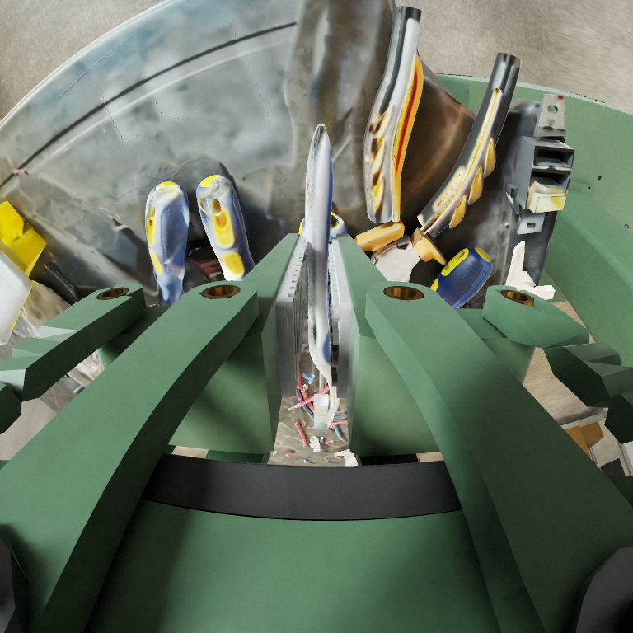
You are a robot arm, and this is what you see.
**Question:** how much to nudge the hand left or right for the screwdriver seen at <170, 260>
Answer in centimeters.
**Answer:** For the screwdriver seen at <170, 260>: 8.9 cm to the left.

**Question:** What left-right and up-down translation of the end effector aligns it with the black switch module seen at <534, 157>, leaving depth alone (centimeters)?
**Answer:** Jog 11.9 cm to the right and 5.7 cm up.

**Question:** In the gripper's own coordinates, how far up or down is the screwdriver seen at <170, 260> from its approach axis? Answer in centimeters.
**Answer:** In the gripper frame, the vertical correction needed to align with the screwdriver seen at <170, 260> is 1.0 cm down.

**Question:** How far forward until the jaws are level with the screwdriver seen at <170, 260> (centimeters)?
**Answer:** 5.7 cm in the pointing direction.

